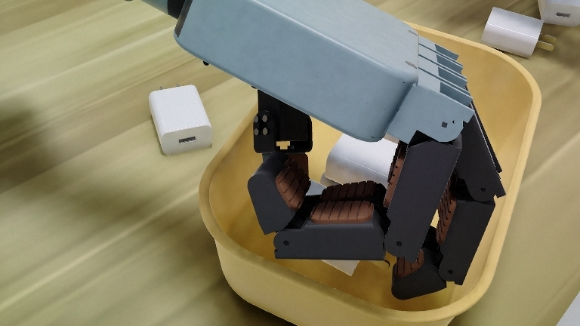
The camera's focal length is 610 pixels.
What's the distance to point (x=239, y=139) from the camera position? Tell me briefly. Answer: The scene depth at point (x=239, y=139) is 36.2 cm.
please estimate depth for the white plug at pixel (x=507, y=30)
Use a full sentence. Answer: The depth of the white plug at pixel (x=507, y=30) is 53.7 cm.
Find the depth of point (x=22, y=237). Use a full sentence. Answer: The distance from the camera to point (x=22, y=237) comes out to 38.2 cm.
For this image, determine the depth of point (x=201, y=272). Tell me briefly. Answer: Point (x=201, y=272) sits 37.2 cm from the camera.
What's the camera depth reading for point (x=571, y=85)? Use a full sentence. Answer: The estimated depth of point (x=571, y=85) from the camera is 52.3 cm.
